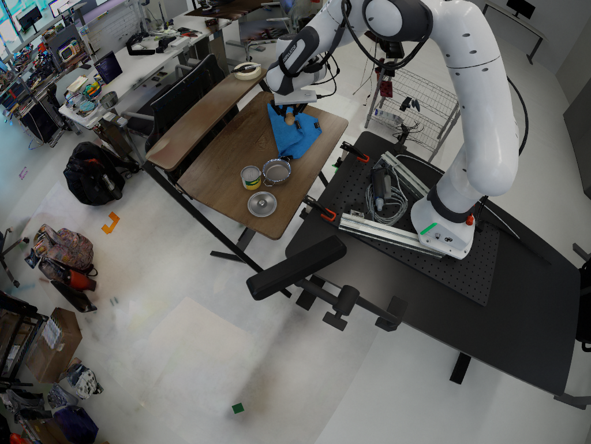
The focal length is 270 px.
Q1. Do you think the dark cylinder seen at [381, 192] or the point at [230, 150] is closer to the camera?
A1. dark cylinder seen at [381, 192]

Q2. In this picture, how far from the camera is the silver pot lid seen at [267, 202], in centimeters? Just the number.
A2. 89.4

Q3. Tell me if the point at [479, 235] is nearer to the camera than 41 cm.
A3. no

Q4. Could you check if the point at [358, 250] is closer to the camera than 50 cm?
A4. no

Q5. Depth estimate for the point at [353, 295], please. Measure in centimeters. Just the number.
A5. 47.3

